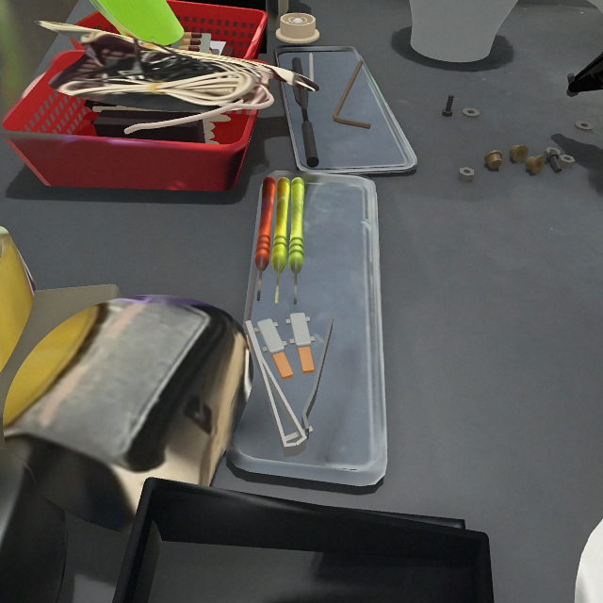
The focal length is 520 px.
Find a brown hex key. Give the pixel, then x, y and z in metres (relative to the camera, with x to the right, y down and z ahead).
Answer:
(350,84), at (0.049, -0.217, 0.516)

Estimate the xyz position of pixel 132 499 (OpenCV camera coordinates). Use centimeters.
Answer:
(-6.5, 7.6, 19.8)

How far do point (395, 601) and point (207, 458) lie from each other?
3.88 inches

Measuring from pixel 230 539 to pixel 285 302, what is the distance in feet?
0.503

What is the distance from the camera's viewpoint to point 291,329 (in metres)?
0.301

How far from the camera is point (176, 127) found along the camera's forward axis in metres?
0.371

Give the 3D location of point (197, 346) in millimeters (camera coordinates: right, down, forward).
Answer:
(-53, 23, 263)

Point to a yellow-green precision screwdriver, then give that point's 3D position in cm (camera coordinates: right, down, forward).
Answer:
(277,243), at (-1.6, -3.8, 34.0)

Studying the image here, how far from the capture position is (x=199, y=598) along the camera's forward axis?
18.3 centimetres

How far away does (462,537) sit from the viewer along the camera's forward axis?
185 millimetres

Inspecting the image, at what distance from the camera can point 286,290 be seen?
32.4 centimetres

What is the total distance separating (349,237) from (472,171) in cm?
13.3

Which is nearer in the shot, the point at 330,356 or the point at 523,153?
the point at 330,356

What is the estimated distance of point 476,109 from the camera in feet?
1.624

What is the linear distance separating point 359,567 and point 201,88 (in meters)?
0.341

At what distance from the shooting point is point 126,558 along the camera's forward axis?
6.00 inches

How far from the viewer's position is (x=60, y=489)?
19.7 centimetres

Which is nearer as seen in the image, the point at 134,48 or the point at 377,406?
the point at 377,406

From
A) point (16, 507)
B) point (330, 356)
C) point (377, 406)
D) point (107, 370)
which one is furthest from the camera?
point (330, 356)
